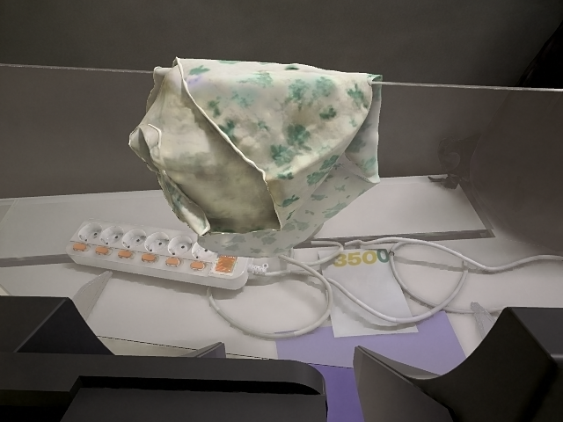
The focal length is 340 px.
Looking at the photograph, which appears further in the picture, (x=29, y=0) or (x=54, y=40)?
(x=54, y=40)

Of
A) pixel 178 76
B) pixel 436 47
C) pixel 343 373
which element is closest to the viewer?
pixel 178 76

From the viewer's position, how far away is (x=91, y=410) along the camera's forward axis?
0.04 metres

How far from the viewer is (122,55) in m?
0.54

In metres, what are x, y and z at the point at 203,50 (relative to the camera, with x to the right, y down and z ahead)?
(-0.124, -0.256, 0.546)

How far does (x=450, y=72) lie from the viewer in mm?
603

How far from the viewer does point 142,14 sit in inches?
19.71

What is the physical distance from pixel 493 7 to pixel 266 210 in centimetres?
53.8

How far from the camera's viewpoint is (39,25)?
19.76 inches

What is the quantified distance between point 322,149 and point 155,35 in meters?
0.46

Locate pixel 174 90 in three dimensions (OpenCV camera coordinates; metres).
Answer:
(-0.061, -0.069, 0.196)

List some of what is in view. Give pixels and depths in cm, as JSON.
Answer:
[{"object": "green patterned cloth", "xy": [213, 162], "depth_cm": 20.4}]

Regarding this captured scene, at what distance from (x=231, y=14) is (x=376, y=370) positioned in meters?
0.53

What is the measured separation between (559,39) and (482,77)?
0.523ft

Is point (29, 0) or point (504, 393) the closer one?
point (504, 393)

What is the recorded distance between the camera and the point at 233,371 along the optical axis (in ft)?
0.13

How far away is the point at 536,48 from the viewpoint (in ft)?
1.91

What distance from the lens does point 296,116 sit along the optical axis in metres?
0.20
